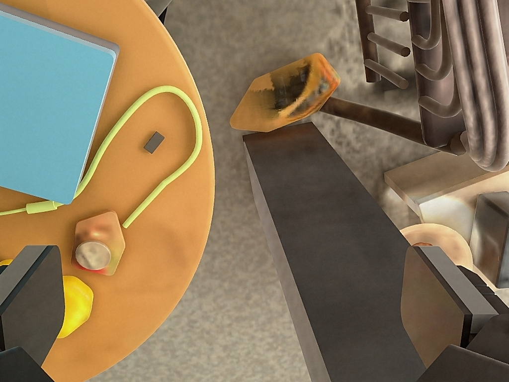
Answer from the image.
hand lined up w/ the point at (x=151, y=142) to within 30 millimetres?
no

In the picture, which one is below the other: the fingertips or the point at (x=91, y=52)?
the fingertips

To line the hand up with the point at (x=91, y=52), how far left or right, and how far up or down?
left by 66 millimetres, up by 46 millimetres

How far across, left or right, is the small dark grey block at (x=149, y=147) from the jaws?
left by 47 millimetres

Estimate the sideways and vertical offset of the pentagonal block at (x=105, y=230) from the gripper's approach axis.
left by 76 millimetres, down by 58 millimetres

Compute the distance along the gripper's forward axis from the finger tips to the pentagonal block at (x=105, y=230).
184 millimetres

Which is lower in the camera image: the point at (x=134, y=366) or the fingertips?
the point at (x=134, y=366)

